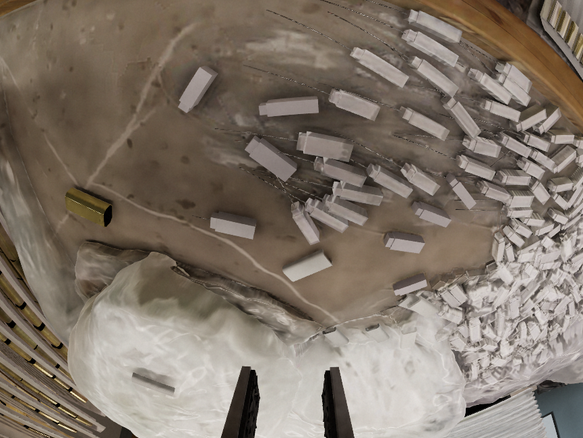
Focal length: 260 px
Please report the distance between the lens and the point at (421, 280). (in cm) It's about 17.7 cm away.
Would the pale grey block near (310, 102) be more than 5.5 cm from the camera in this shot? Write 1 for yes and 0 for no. 1
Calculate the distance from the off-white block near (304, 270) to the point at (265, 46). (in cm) Around 13.5 cm, point to point.
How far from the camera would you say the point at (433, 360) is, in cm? It's roughly 19.9 cm from the lens.
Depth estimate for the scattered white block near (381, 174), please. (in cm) About 12.6 cm.
